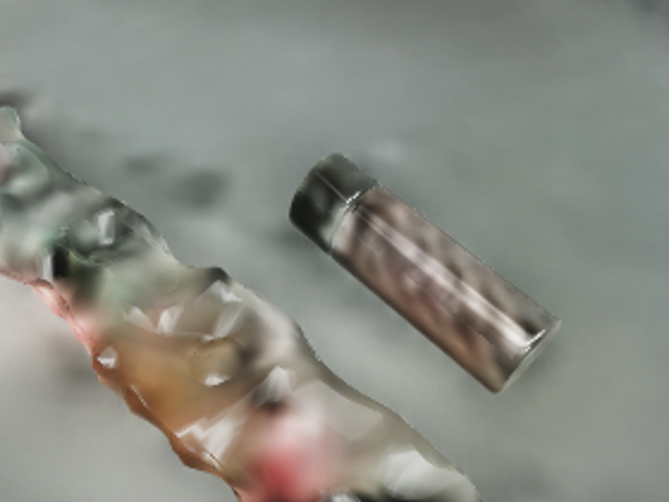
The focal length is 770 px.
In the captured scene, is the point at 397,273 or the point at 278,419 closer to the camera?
the point at 278,419

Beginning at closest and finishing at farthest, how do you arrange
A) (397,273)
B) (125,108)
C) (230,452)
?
1. (230,452)
2. (397,273)
3. (125,108)

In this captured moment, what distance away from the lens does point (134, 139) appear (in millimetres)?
155

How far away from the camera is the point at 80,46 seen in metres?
0.171

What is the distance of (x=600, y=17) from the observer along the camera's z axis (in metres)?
0.218

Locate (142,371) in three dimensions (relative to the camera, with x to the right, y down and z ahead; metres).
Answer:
(-0.029, 0.018, 0.112)

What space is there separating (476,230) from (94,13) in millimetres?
101

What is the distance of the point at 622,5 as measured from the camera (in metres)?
0.223

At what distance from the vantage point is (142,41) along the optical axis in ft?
0.579

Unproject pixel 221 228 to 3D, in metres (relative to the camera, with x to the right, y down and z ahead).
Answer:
(-0.022, -0.004, 0.144)

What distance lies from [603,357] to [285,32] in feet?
0.337

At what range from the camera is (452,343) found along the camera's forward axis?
13.0 centimetres

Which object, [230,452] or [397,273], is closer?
[230,452]

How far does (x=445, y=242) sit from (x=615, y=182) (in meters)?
0.059

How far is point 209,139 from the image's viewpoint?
16.0 cm

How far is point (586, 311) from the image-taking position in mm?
150
